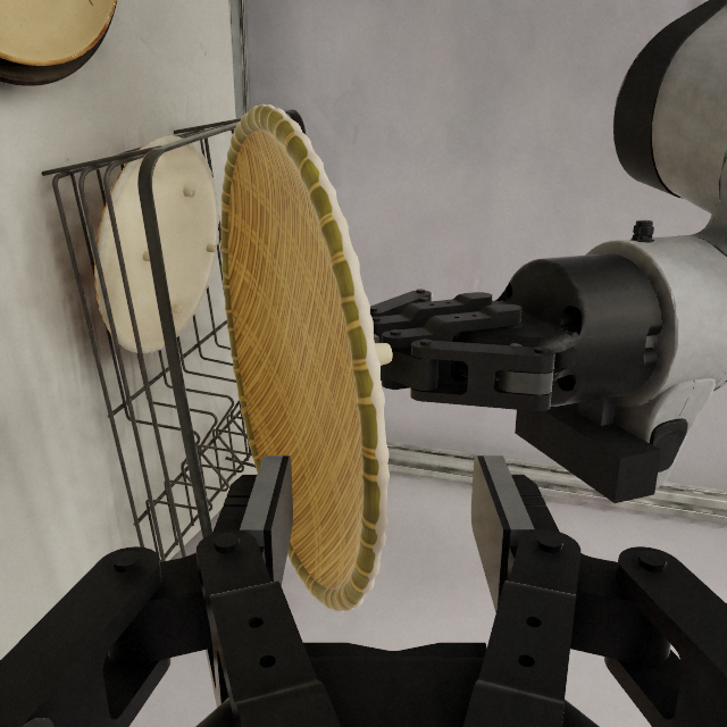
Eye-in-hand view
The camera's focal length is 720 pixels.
Question: How far does the camera sit from the dark wire dish rack at column 172, row 350? Use a full sentence.
Answer: Along the camera's viewing axis, the dark wire dish rack at column 172, row 350 is 0.502m out.

Question: Pick the farther one: point column 289, row 565 or point column 297, row 208. Use a full sentence.
Answer: Of point column 289, row 565 and point column 297, row 208, the one sitting further away is point column 289, row 565.

Question: Is point column 336, row 147 nearer to the camera than point column 652, row 372, or the other way round? Use a full sentence.
Answer: The nearer to the camera, of point column 652, row 372 and point column 336, row 147, is point column 652, row 372.

Question: Of point column 561, row 414 and point column 160, row 252, which lies nearer to the camera? Use a full sentence.
Answer: Of point column 561, row 414 and point column 160, row 252, the shallower in depth is point column 561, row 414.

Question: Estimate depth: point column 107, row 506. Use a full sentence.
Answer: Relative to the camera, point column 107, row 506 sits at a depth of 0.631m.

